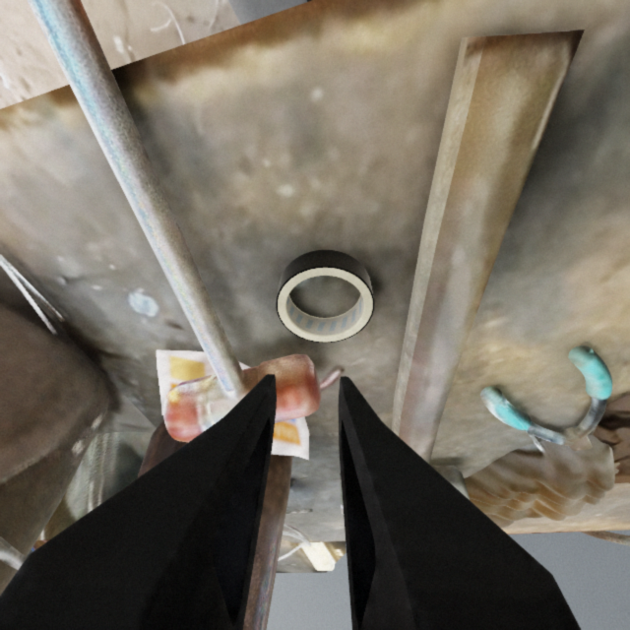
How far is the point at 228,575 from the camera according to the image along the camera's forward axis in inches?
3.08

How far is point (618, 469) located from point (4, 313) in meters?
0.491

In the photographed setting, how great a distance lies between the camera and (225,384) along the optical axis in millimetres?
164

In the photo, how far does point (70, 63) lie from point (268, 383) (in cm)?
11.2

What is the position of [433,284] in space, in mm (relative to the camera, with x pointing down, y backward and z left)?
(-12, -126, -48)

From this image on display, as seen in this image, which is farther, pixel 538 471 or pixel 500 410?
pixel 538 471

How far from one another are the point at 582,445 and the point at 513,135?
25.5 cm

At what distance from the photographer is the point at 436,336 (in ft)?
0.460

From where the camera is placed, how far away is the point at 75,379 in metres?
0.211

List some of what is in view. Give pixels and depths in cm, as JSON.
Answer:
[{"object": "teal handled pliers", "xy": [603, 383], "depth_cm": 18.4}, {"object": "red headed mallet", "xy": [73, 37], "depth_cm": 9.0}]

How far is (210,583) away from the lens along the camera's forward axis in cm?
5.3

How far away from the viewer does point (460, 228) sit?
0.110 meters

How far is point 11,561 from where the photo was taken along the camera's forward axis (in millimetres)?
130

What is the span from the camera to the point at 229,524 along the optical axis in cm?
8.5

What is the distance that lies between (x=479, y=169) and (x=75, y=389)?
259mm

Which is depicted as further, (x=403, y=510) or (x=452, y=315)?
(x=452, y=315)

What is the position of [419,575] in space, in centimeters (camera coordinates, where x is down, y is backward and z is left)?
(3.2, -3.8, -1.3)

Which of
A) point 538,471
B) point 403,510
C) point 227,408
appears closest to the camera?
point 403,510
